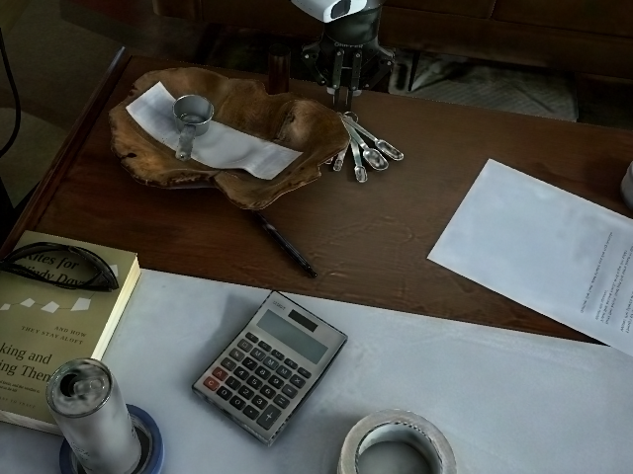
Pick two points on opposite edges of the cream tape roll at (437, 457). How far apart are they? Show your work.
Actual span ≈ 10.0 cm
Edges: (344, 441), (448, 441)
Apparent span = 448 - 344 = 104 px
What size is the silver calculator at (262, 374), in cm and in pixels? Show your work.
Actual span ≈ 14.4 cm
Edges: (228, 418), (311, 313)
Apparent span = √((311 - 228)² + (418 - 313)²) = 134 px
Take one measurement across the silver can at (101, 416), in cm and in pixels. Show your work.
Actual span ≈ 5.4 cm
Edges: (62, 431), (126, 407)
Apparent span = √((126 - 62)² + (431 - 407)²) = 68 px
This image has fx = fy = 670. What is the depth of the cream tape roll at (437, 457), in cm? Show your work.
Distance = focal length · actual span / apparent span = 670 · 10.0 / 104 = 64.4 cm
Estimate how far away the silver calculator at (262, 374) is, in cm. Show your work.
Distance = focal length · actual span / apparent span = 670 · 14.4 / 134 = 72.0 cm
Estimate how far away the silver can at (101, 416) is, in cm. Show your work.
Distance = focal length · actual span / apparent span = 670 · 5.4 / 68 = 53.2 cm
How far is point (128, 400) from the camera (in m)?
0.698
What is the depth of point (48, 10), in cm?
180.7
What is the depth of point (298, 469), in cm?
66.3
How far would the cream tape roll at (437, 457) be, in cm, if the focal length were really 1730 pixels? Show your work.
Distance = focal length · actual span / apparent span = 1730 · 10.0 / 104 = 166.3 cm
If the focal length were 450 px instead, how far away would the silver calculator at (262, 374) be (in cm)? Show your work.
Distance = focal length · actual span / apparent span = 450 · 14.4 / 134 = 48.4 cm
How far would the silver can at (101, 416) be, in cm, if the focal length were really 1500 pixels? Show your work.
Distance = focal length · actual span / apparent span = 1500 · 5.4 / 68 = 119.1 cm
